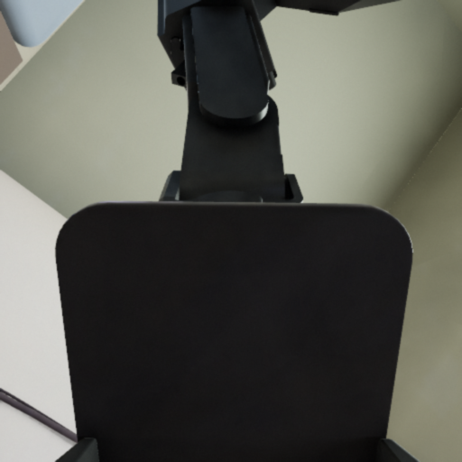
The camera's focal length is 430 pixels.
(1) Compare the surface at (262,193) and the surface at (220,53): which is nearer the fingertips?
Solution: The surface at (262,193)
(2) What's the offset between my fingertips and the surface at (234,49), per axis of my own frame?
Solution: 0.1 cm to the left; 11.4 cm up; 24.7 cm forward
